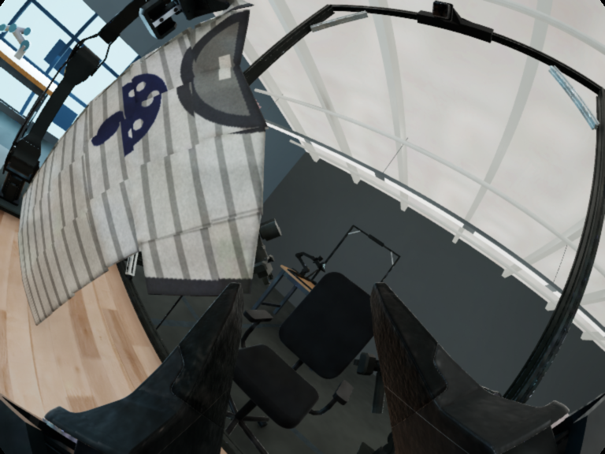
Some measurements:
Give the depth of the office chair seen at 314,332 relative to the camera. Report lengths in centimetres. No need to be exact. around 139 centimetres
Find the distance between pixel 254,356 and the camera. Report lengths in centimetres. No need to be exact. around 120 centimetres
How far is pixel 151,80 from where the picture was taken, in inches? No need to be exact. around 9 inches
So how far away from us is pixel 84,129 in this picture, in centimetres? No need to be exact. around 22 centimetres
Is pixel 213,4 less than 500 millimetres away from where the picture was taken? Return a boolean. true
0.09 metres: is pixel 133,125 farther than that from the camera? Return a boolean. true
